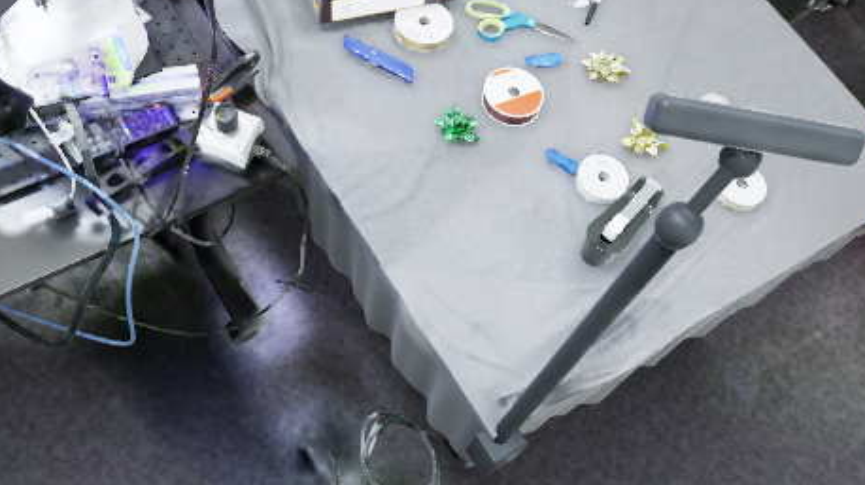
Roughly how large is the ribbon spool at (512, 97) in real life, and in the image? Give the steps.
Real size ≈ 10.2 cm
Endpoints: (482, 97), (543, 97)
Size in pixels = 543 − 482 = 61 px
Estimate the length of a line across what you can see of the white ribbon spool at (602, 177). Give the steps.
Real size ≈ 8.3 cm
Endpoints: (583, 197), (618, 162)
Size in pixels = √((618 − 583)² + (197 − 162)²) = 49 px
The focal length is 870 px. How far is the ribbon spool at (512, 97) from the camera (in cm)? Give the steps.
Distance = focal length × real size / size in pixels = 870 × 10.2 / 61 = 145.5 cm
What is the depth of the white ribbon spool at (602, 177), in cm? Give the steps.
Distance = focal length × real size / size in pixels = 870 × 8.3 / 49 = 147.4 cm
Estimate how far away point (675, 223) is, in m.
0.721
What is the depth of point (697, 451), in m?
2.005
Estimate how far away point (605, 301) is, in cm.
85.4
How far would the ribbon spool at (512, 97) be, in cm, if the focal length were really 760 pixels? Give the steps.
Distance = focal length × real size / size in pixels = 760 × 10.2 / 61 = 127.1 cm
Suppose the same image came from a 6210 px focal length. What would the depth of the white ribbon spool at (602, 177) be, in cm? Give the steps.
Distance = focal length × real size / size in pixels = 6210 × 8.3 / 49 = 1051.9 cm
